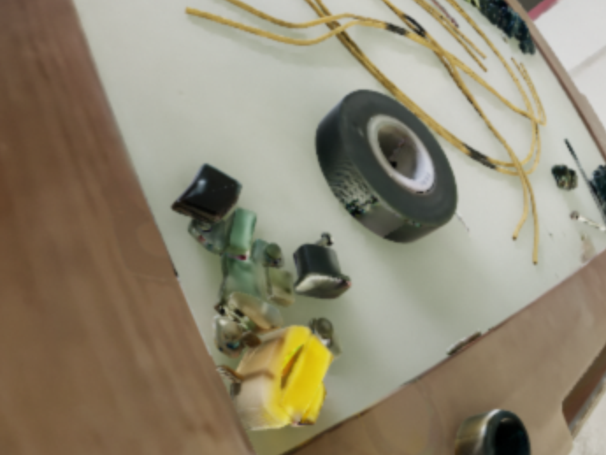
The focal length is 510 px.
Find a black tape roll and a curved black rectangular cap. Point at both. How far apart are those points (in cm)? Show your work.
Black tape roll: pixel (355, 174), depth ≈ 20.6 cm
Curved black rectangular cap: pixel (197, 199), depth ≈ 16.1 cm
Difference in the image plane ≈ 6.1 cm
Depth difference = 20.6 - 16.1 = 4.5 cm
Straight-line distance = sqrt(difference in the image plane^2 + depth difference^2) = sqrt(6.1^2 + 4.5^2) = 7.6 cm
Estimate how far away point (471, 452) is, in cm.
18.7
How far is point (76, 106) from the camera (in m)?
0.16
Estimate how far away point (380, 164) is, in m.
0.21
